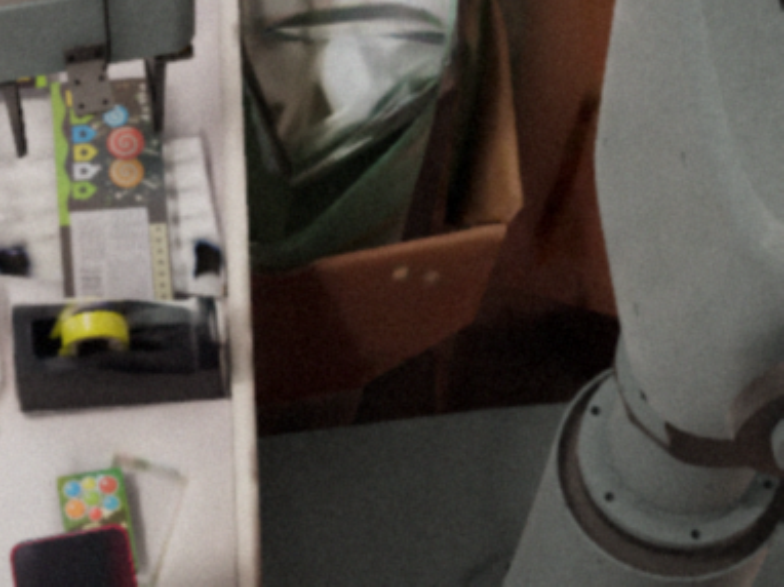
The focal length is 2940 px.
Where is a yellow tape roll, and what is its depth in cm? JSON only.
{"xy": [93, 325], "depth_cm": 205.5}
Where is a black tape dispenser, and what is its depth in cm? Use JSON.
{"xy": [175, 349], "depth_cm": 210.0}
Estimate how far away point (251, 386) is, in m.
2.109
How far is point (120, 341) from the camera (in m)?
2.066
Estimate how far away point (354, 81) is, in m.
2.356
